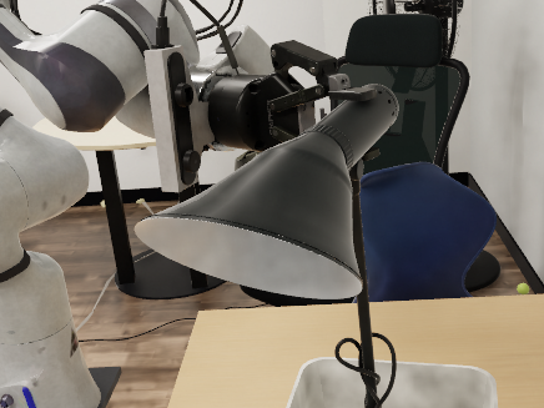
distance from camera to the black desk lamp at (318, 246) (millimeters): 378
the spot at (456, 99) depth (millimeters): 2098
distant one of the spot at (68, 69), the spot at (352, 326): spot at (352, 326)
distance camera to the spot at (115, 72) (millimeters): 664
